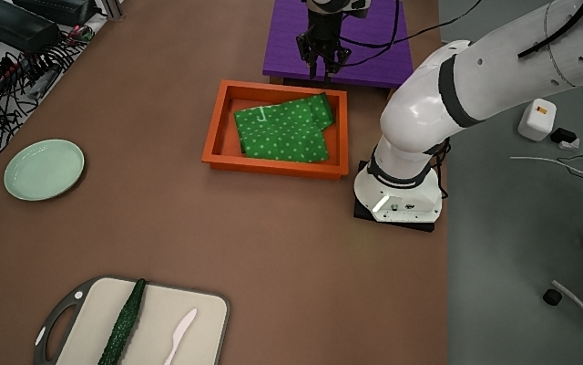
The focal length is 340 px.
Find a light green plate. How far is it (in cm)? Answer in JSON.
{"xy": [52, 161], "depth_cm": 88.4}
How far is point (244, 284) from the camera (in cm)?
75.6
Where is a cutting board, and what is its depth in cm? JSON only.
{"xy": [206, 348], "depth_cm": 67.8}
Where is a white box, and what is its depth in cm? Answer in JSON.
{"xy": [534, 116], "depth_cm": 196.4}
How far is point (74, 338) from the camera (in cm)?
67.3
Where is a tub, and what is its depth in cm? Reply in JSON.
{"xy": [219, 143], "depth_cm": 94.6}
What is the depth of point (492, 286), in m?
1.525
